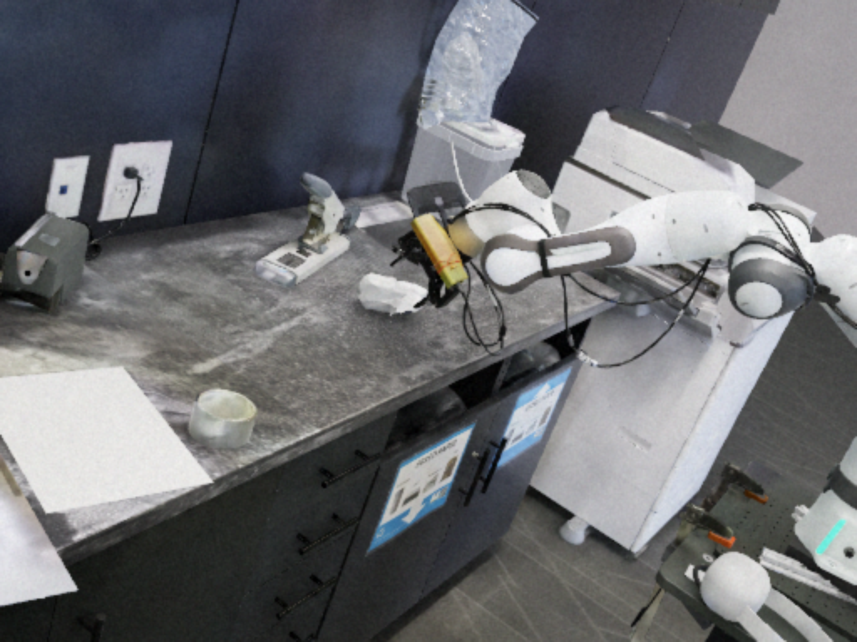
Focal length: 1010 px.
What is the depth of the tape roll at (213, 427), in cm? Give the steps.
Physical size ≈ 8.5 cm
Edges: (192, 412), (252, 427)
Size in the image = sqrt((252 - 192)^2 + (427 - 412)^2) = 62 px
Distance = focal length * physical size / size in the image = 1010 * 8.5 / 62 = 138.5 cm
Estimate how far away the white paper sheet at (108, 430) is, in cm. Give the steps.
Physical size ≈ 22.0 cm
Edges: (8, 448), (165, 420)
Size in the image = sqrt((165 - 8)^2 + (448 - 420)^2) = 159 px
Distance = focal length * physical size / size in the image = 1010 * 22.0 / 159 = 139.7 cm
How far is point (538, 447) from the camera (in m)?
2.642
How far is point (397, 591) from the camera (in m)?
2.275
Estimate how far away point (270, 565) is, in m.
1.668
